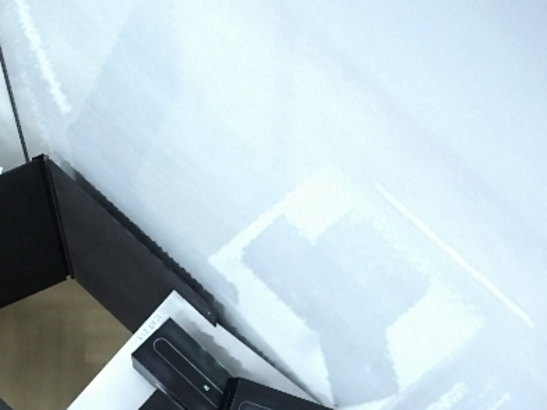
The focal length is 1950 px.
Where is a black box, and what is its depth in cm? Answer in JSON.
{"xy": [169, 343], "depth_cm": 350.7}
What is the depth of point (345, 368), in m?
3.252
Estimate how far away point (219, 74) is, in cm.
267.6
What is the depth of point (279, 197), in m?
2.862
